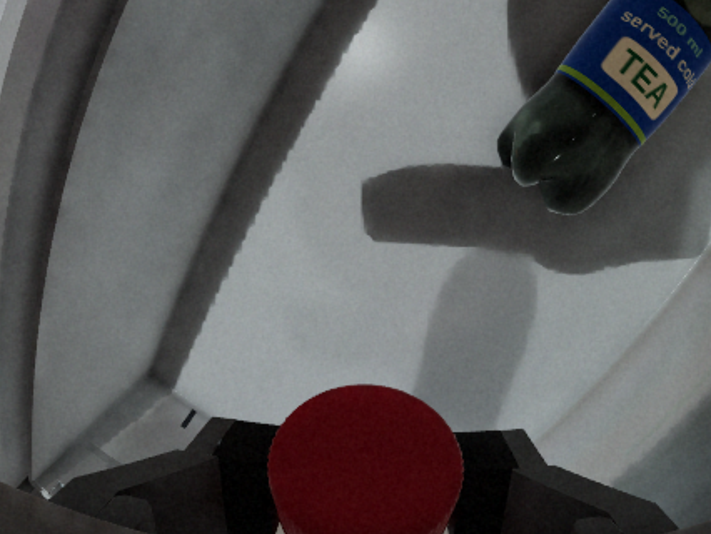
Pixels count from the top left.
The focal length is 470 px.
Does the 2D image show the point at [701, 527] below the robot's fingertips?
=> yes
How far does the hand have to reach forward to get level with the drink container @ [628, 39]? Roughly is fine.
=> 0.11 m
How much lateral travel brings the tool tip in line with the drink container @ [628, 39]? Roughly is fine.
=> right: 0.12 m
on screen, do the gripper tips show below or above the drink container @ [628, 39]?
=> below
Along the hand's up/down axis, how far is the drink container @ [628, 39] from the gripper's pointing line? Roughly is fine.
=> up: 0.13 m
